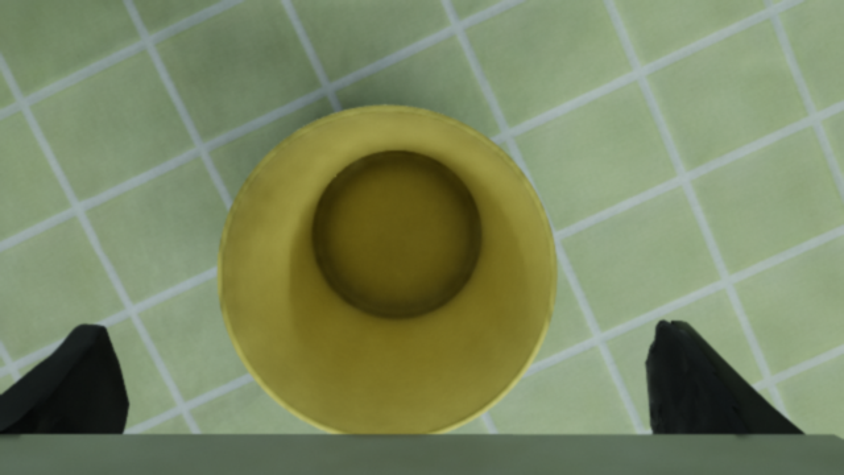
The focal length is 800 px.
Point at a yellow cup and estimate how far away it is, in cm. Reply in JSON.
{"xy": [398, 221], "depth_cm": 25.4}
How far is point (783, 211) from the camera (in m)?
0.277
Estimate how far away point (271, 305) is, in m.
0.205
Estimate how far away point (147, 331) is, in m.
0.282
